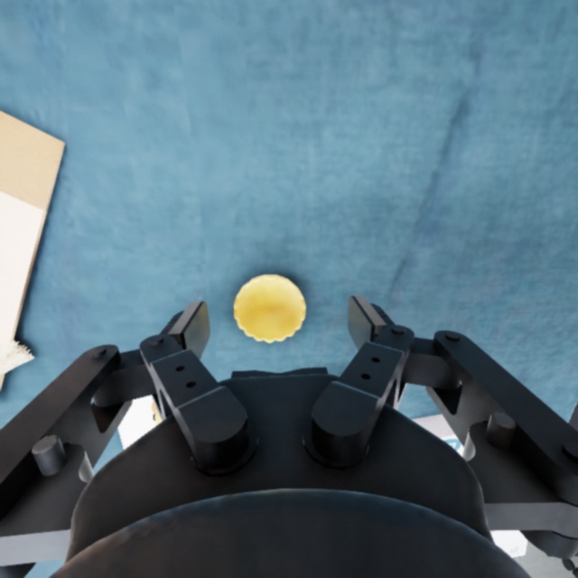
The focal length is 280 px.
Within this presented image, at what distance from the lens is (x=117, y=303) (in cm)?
19.3

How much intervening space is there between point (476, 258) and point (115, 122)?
242 millimetres

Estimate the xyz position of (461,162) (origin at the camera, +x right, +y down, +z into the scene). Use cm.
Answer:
(10.6, -7.8, 17.0)

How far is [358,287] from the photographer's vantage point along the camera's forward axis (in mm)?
196

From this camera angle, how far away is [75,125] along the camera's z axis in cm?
15.5

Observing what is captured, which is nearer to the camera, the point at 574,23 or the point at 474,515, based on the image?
the point at 474,515

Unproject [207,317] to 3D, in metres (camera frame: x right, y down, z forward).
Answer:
(-0.044, 0.015, 0.149)

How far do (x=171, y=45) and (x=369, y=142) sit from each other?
4.65 inches

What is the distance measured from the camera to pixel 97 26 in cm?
14.0

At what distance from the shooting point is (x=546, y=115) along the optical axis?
0.16 m

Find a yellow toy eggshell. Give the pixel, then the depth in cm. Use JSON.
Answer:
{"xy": [256, 301], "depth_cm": 19.3}

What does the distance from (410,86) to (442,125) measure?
30 millimetres

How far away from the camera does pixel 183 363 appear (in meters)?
0.08

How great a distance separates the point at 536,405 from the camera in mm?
72

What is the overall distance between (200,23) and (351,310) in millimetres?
167

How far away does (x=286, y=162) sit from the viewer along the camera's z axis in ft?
0.54

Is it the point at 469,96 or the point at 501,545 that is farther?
the point at 501,545

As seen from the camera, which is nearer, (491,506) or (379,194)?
(491,506)
